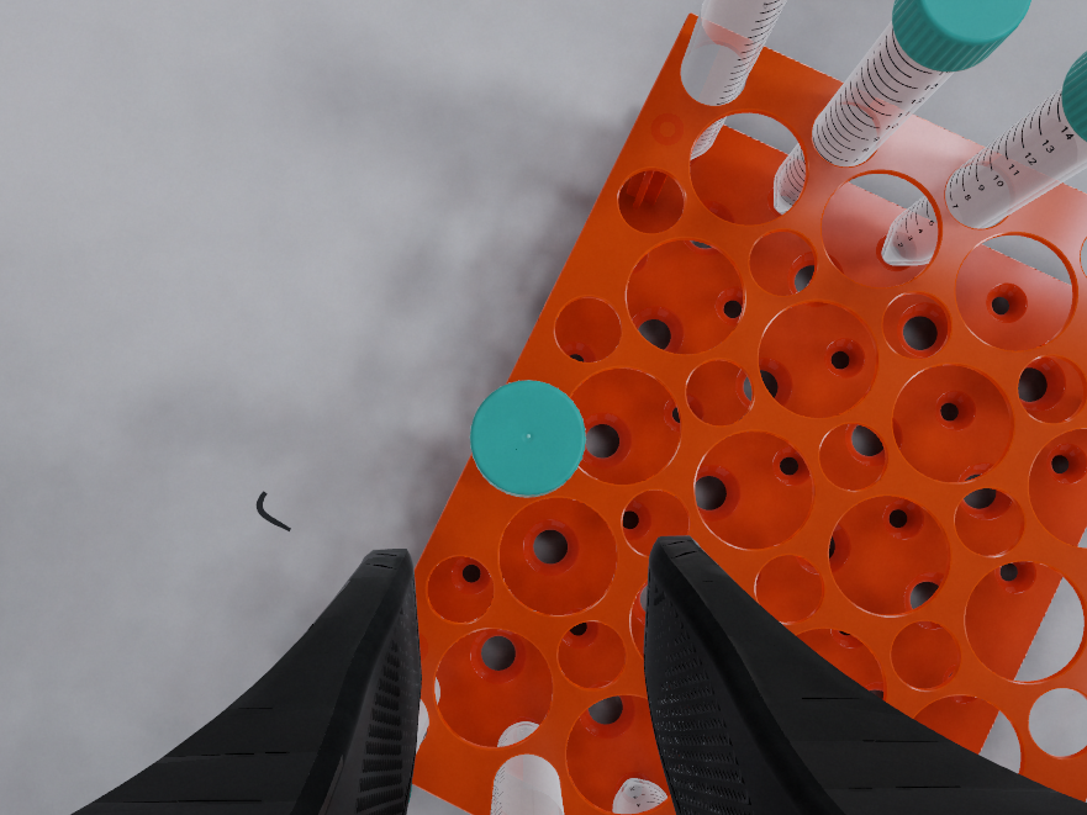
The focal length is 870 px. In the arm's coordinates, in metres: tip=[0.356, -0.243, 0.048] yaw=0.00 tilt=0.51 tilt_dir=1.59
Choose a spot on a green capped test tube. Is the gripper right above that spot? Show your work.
Green capped test tube: pixel (1006, 183)
Where the gripper would land: (524, 545)
Gap right in the image ≈ 0.110 m
Gap up in the image ≈ 0.082 m
Image right, in the arm's axes = (cos(yaw), sin(yaw)) = (cos(0.00), sin(0.00)) = (1.000, 0.000)
Image up, in the arm's axes = (-sin(yaw), cos(yaw)) = (0.000, 1.000)
Move = gap right * image right + gap up * image up = 0.110 * (1.000, 0.000) + 0.082 * (0.000, 1.000) = (0.110, 0.082) m
New position = tip + move = (0.356, -0.243) + (0.110, 0.082) = (0.466, -0.161) m
Length of the move = sqrt(0.110^2 + 0.082^2) = 0.137 m
Lined up (within 0.02 m)? 0.137 >= 0.02, so no
